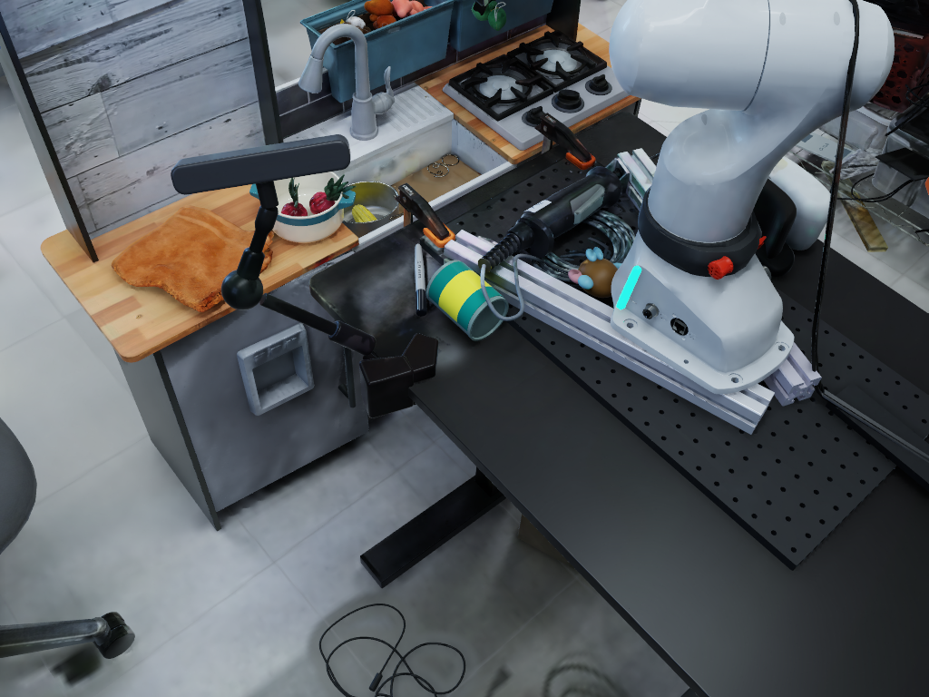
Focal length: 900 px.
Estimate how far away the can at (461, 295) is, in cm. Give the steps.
True size ≈ 10.4 cm
Edge pixels: (435, 271), (497, 328)
Size in the image = √((497 - 435)² + (328 - 271)²) = 84 px
Depth = focal length × true size / size in the image = 900 × 10.4 / 84 = 111.4 cm
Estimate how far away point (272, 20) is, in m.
2.83
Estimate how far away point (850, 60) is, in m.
0.79
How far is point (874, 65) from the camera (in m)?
0.80
